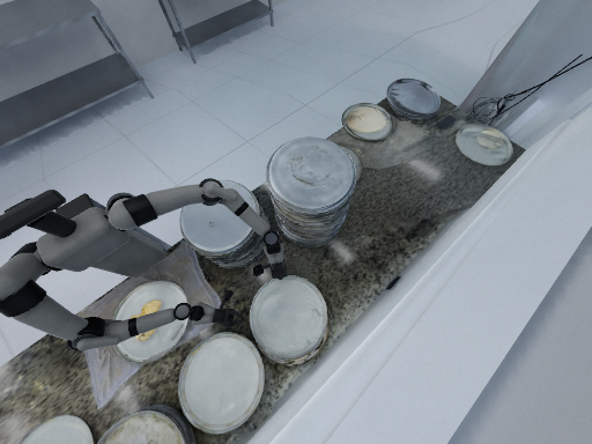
> farther from camera: the surface at (204, 391) or the empty pan at (411, 94)?
A: the surface at (204, 391)
B: the empty pan at (411, 94)
B
> Can you tell how far the surface at (503, 163) is from the camera?
A: 79.2 inches
B: 54.5 inches
C: 37.4 inches
D: 115.2 inches
B
> Does the surface at (13, 291) lie farther from the camera than the surface at (123, 290)?
A: No
B: Yes
A
> What is the distance between the camera and the surface at (311, 308)?
A: 82.5 inches
B: 20.4 inches
C: 41.0 inches
D: 10.1 inches
C
